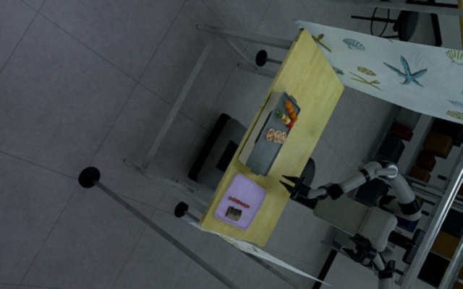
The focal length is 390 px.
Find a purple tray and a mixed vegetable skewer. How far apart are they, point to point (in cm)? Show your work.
Purple tray: pixel (252, 193), depth: about 190.3 cm
Mixed vegetable skewer: pixel (282, 118), depth: about 173.0 cm
Gap across the image: about 37.3 cm
Depth gap = 190.3 - 173.0 = 17.3 cm
Straight-line distance = sqrt(gap across the image^2 + depth gap^2) = sqrt(37.3^2 + 17.3^2) = 41.1 cm
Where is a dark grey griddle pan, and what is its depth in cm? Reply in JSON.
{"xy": [268, 155], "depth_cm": 178.7}
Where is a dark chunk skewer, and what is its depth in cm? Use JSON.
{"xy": [235, 214], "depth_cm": 182.4}
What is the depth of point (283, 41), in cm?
187.9
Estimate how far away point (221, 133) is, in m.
2.541
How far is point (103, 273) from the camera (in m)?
2.372
